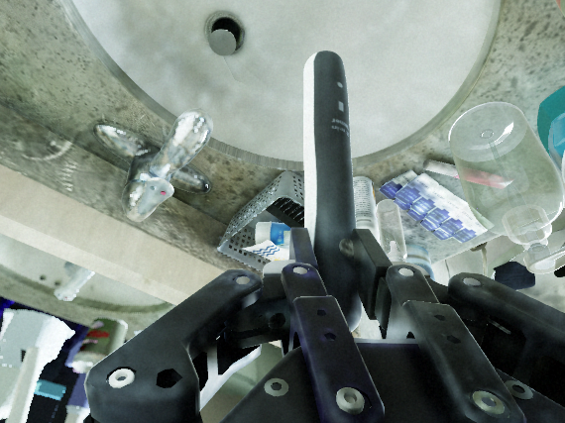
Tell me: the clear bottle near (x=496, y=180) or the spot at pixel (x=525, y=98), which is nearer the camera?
The clear bottle near (x=496, y=180).
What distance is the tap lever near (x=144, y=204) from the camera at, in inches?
Around 14.9 in.
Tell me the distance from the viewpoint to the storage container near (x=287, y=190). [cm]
Around 45.7 cm.
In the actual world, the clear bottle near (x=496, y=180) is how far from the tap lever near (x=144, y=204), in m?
Around 0.318 m.
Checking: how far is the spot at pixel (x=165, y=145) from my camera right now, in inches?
Around 15.0 in.
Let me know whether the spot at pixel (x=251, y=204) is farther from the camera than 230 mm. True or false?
True.
